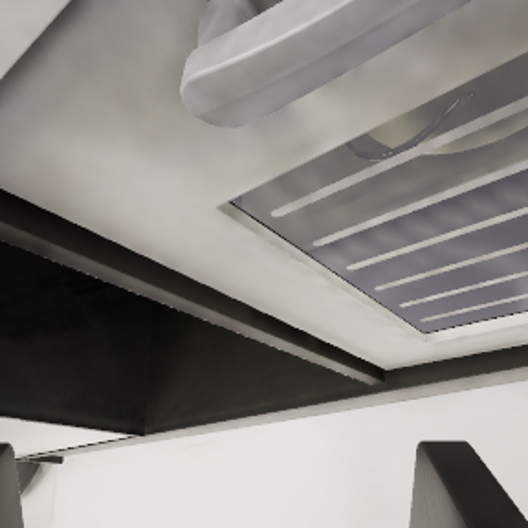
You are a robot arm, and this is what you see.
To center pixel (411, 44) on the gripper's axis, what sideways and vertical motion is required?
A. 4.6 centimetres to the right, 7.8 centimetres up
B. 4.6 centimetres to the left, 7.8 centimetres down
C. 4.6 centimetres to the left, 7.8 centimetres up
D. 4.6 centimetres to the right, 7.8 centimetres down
A
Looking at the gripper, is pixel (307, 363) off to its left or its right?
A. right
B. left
A
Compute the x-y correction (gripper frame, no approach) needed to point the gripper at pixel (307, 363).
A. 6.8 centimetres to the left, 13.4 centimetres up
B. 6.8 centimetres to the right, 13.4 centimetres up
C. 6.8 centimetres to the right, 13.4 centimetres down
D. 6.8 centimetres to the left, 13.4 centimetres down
C
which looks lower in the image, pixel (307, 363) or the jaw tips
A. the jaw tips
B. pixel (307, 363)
A
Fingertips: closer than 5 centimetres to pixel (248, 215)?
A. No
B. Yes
A
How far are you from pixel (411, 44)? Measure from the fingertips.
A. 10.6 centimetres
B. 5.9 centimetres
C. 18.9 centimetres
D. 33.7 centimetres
A
